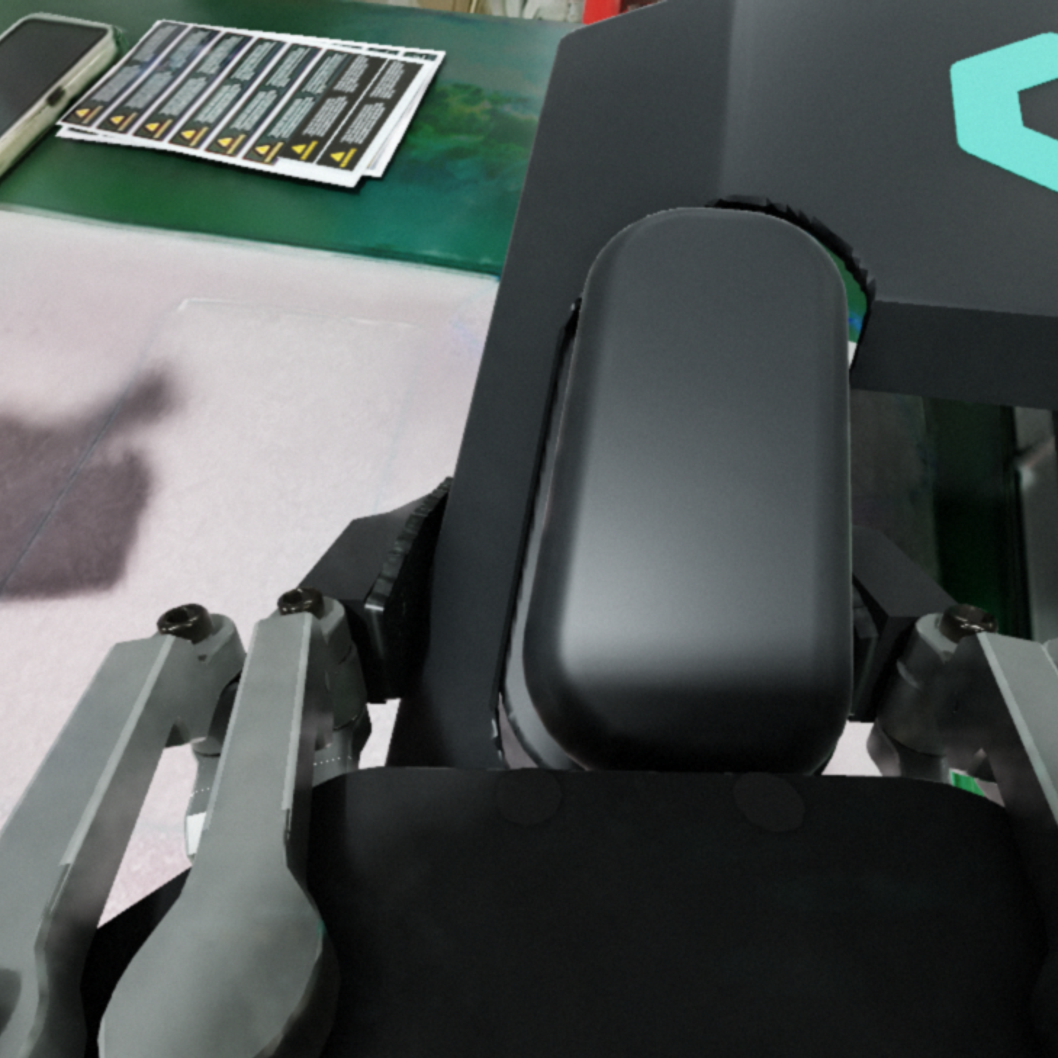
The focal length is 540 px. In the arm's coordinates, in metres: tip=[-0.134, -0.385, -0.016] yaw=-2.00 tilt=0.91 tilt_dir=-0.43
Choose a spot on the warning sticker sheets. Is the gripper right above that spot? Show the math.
Warning sticker sheets: pixel (322, 128)
Going straight down, the gripper lands at: (590, 595)
Offset right in the picture ≈ -0.166 m
Offset up in the picture ≈ 0.303 m
Picture right, in the arm's axes = (cos(yaw), sin(yaw)) = (cos(-2.00), sin(-2.00)) = (-0.416, -0.909)
Picture up, in the arm's axes = (-sin(yaw), cos(yaw)) = (0.909, -0.416)
Move = offset right × picture right + offset up × picture up = -0.166 × (-0.416, -0.909) + 0.303 × (0.909, -0.416) = (0.344, 0.025) m
New position = tip + move = (-0.134, -0.385) + (0.344, 0.025) = (0.210, -0.360) m
Length of the move = √(0.344² + 0.025²) = 0.345 m
Lined up (within 0.02 m)? 0.345 ≥ 0.02, so no
